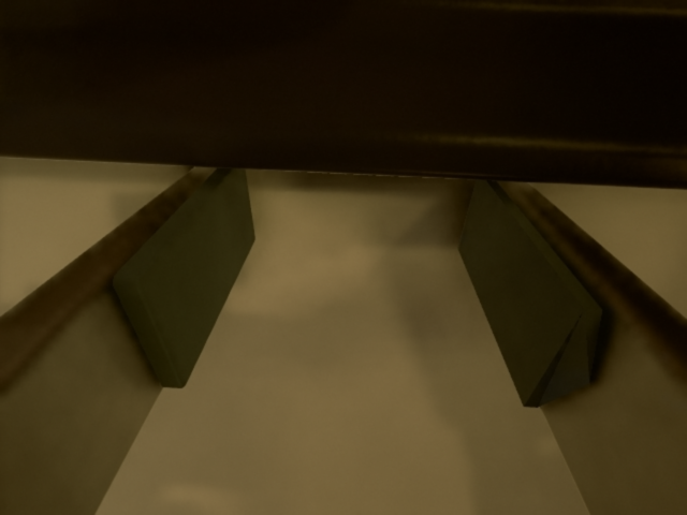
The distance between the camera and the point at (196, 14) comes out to 0.061 metres.
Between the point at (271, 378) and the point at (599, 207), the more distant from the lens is the point at (271, 378).
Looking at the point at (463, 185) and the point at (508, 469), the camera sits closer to the point at (463, 185).
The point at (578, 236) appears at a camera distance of 0.048 metres.
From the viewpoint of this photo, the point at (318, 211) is 0.084 metres away.
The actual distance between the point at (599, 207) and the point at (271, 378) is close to 0.107 metres.
